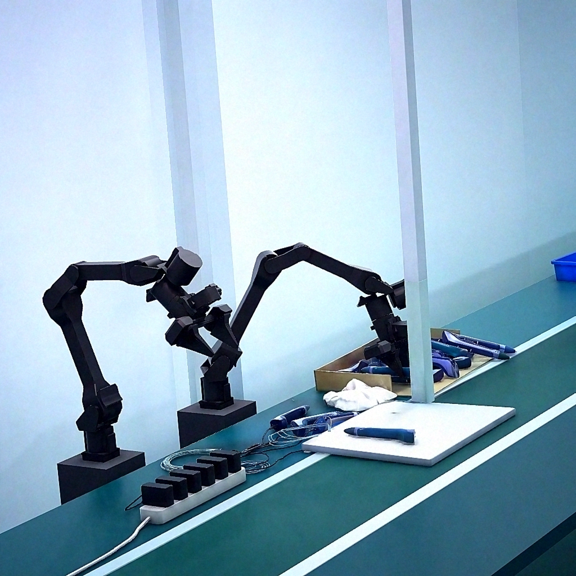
<question>Judge whether the crumpled white cloth @ (359, 397) lies more than 3 m away from the camera.
[1] No
[2] Yes</question>
<answer>2</answer>
<question>Estimate the distance between the camera and pixel (273, 320).
[1] 3.25 m
[2] 8.94 m
[3] 6.38 m
[4] 4.55 m</question>
<answer>3</answer>
<question>Depth to the pen @ (472, 347), please.
[1] 2.59 m
[2] 4.64 m</question>
<answer>2</answer>
<question>What's nearer the camera in this picture, the white board @ (441, 428) or pixel (14, 31)?
[1] pixel (14, 31)
[2] the white board @ (441, 428)</question>
<answer>2</answer>
<question>If I'm looking through this camera, how far away is the grey post @ (398, 56)?
[1] 2.47 m
[2] 4.11 m</question>
<answer>2</answer>
<question>how far is the power strip @ (205, 480) from the white power cable @ (123, 543) in real life
[1] 0.30 m
[2] 0.20 m</question>
<answer>1</answer>
